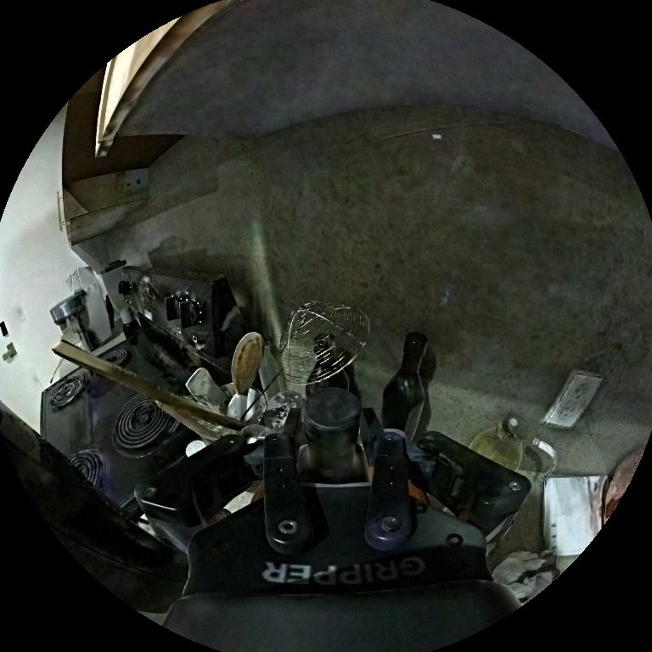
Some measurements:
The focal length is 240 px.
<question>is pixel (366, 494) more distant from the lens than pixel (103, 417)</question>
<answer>no</answer>
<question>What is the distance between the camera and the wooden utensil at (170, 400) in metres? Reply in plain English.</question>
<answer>Approximately 0.199 m.</answer>
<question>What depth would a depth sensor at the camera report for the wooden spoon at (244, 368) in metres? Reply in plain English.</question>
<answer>I'd estimate 0.320 m.</answer>
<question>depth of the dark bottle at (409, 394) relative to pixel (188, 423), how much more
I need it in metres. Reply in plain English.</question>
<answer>It's 0.087 m deeper.</answer>
